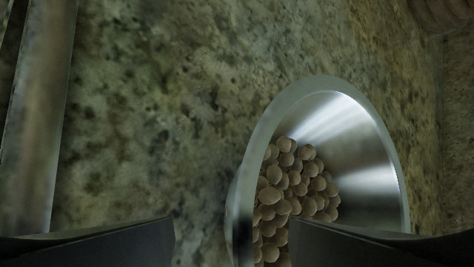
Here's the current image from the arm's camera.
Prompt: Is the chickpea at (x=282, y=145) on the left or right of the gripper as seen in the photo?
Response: Right for the chickpea at (x=282, y=145).

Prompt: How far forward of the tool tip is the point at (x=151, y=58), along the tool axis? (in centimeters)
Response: Approximately 6.3 cm.

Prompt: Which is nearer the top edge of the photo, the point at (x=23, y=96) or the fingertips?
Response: The point at (x=23, y=96) is nearer the top of the photo than the fingertips.

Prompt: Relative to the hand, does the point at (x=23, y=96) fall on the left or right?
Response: Confirmed: left.

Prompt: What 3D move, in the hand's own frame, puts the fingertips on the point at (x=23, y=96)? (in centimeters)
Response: In the end effector's frame, the offset from the fingertips to the point at (x=23, y=96) is 6.5 cm to the left, 4.4 cm up and 1.3 cm forward.

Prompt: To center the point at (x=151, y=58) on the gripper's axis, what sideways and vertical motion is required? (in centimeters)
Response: Correction is 3.7 cm to the left and 4.1 cm up.

